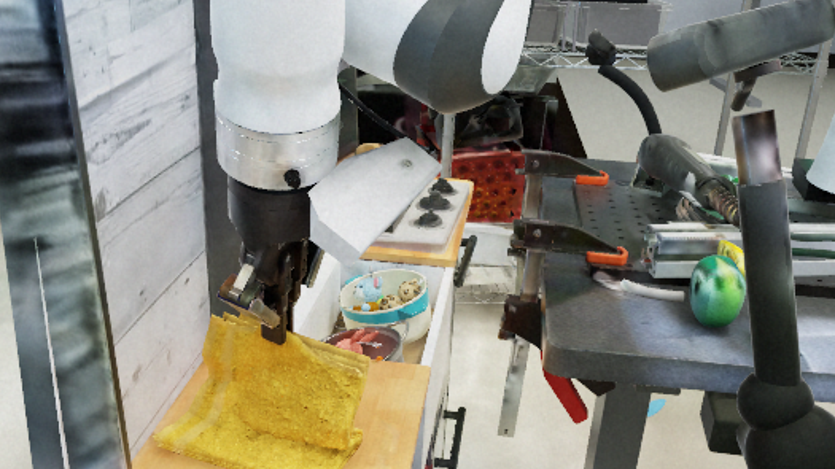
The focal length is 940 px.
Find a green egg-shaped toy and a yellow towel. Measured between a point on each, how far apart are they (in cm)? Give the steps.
Green egg-shaped toy: at (719, 283), depth ≈ 77.6 cm
Yellow towel: at (236, 428), depth ≈ 87.4 cm
Gap across the image ≈ 43.8 cm
Depth gap = 87.4 - 77.6 = 9.8 cm
Straight-line distance = √(gap across the image² + depth gap²) = √(43.8² + 9.8²) = 44.9 cm
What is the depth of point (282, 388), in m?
0.838
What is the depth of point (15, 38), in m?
0.583
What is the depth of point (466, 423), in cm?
203.1
